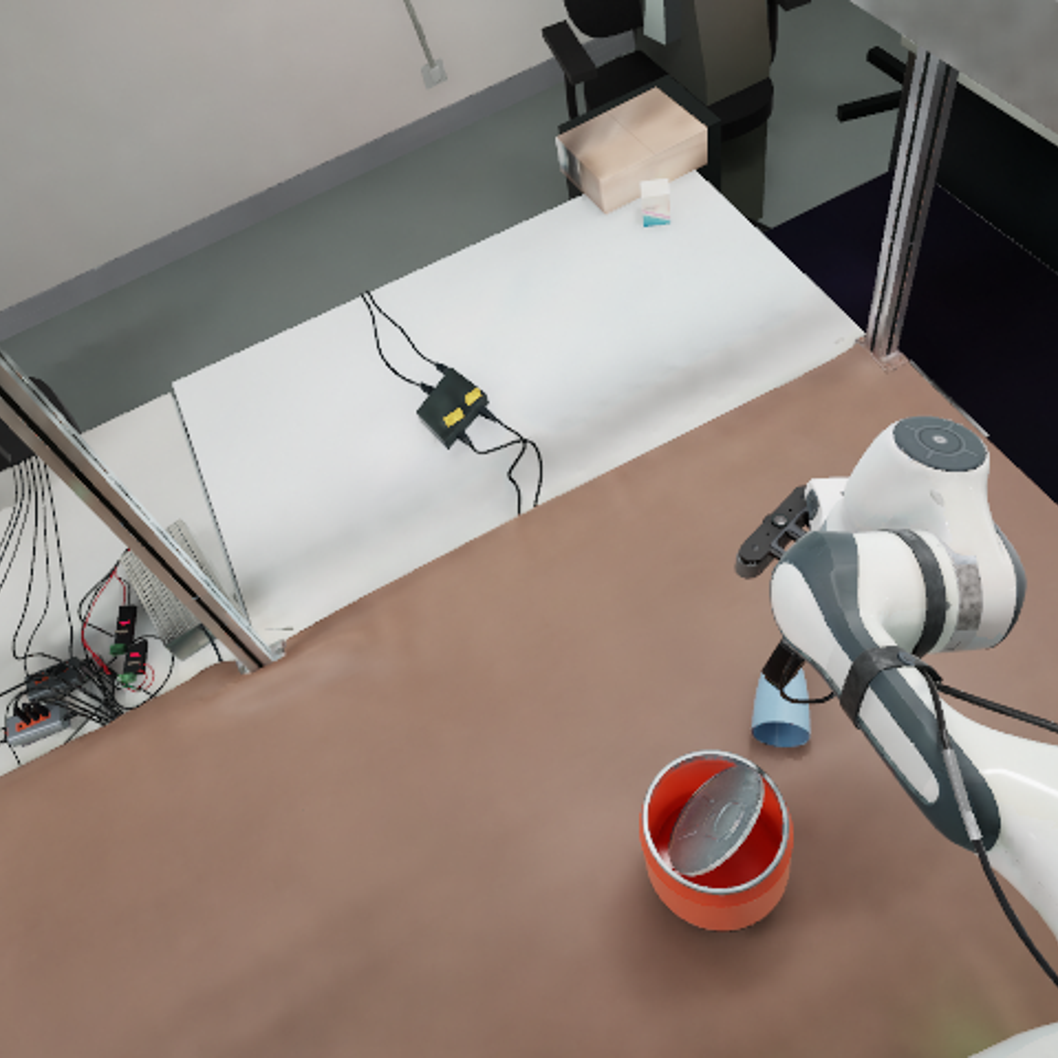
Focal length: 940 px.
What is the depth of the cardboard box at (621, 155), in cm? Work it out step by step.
Physical span ≈ 28.7 cm
Edge pixels: (572, 180), (695, 119)
Span in pixels = sqrt((695 - 572)^2 + (180 - 119)^2) = 137 px
Depth = focal length * physical span / span in pixels = 940 * 28.7 / 137 = 196.9 cm
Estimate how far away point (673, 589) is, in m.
1.506
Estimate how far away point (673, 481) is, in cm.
161.7
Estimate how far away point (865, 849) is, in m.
1.245
